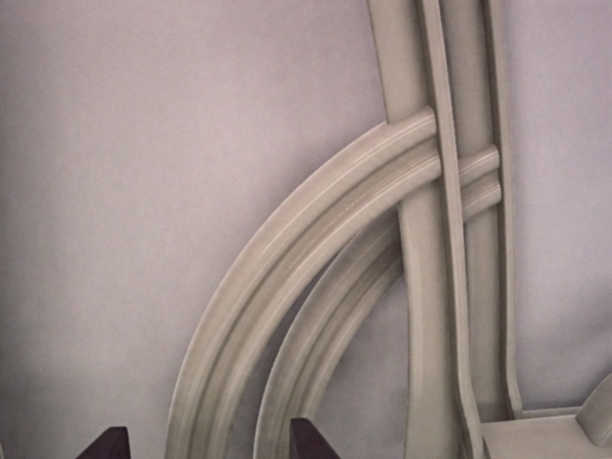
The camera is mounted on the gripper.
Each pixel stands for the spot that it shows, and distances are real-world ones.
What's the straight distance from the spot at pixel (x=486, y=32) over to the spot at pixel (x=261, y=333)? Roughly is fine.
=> ~6 centimetres
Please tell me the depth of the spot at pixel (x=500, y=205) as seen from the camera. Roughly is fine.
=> ~11 centimetres
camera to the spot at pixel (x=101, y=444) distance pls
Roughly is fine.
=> ~9 centimetres
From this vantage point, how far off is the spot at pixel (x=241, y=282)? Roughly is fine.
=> ~9 centimetres
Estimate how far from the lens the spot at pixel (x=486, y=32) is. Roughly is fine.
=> ~9 centimetres
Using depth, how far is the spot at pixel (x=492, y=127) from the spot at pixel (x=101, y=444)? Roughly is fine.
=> ~8 centimetres
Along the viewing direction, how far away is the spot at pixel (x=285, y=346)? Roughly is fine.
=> ~11 centimetres
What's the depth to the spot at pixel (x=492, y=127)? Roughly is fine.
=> ~10 centimetres
